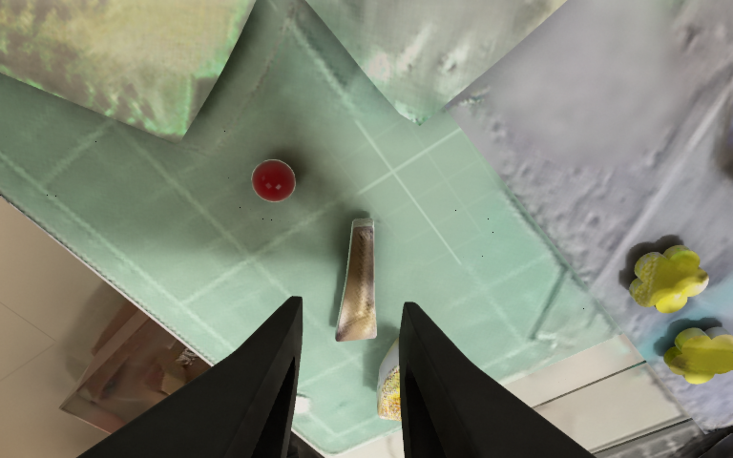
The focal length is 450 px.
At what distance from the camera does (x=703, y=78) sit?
102 millimetres

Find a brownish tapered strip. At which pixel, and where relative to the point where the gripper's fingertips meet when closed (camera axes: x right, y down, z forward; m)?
(354, 326), offset (0.000, 0.007, 0.022)

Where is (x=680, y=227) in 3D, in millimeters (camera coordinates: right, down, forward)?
(86, 0, 122)

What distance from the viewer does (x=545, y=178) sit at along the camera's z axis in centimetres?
11.5

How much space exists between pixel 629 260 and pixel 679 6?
0.217 feet

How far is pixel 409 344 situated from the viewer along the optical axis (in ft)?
0.318

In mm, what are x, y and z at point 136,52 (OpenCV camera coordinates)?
(-47, -36, 92)

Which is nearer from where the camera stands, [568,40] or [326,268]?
[568,40]

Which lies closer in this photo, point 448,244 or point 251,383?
point 251,383

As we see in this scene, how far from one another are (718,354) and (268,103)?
152mm

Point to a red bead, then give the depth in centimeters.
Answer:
(268, 173), 10.6 centimeters

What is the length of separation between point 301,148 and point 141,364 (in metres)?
1.082

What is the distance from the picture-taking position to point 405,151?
0.113 m

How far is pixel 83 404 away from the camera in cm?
106.2

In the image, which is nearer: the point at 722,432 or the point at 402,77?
the point at 402,77

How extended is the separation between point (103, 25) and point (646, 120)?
0.401 ft

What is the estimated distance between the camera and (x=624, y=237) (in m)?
0.124

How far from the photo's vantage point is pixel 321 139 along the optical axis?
4.38 inches

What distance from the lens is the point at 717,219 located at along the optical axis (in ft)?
0.397
